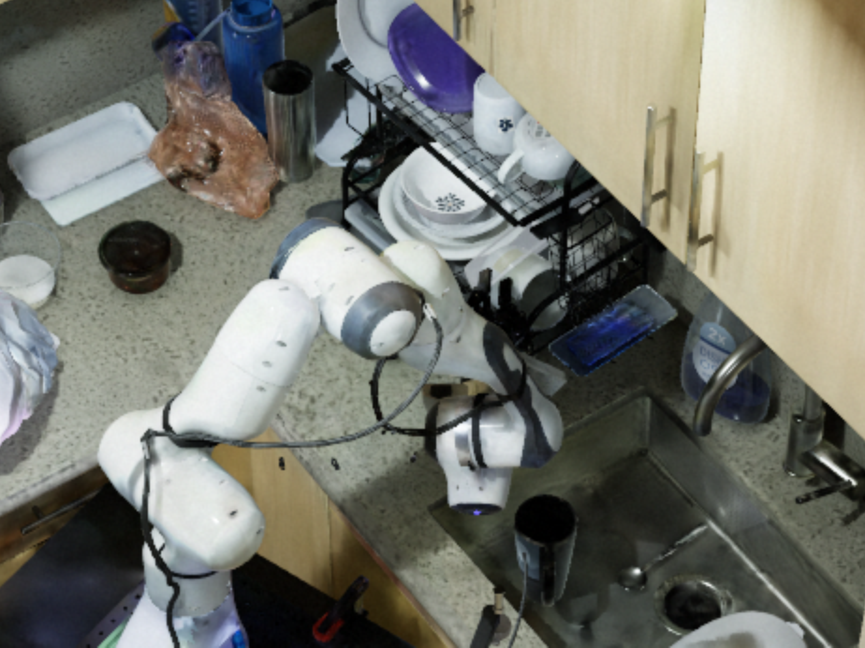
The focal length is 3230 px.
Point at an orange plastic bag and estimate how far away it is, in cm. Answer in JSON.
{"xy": [199, 88], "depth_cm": 478.5}
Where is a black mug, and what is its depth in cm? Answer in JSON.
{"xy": [557, 532], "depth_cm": 448.3}
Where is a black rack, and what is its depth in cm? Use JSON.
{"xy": [455, 133], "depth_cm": 457.6}
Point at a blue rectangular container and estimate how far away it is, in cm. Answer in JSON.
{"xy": [601, 343], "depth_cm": 454.1}
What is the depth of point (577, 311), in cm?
451.7
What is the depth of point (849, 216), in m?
3.584
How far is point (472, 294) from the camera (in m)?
4.436
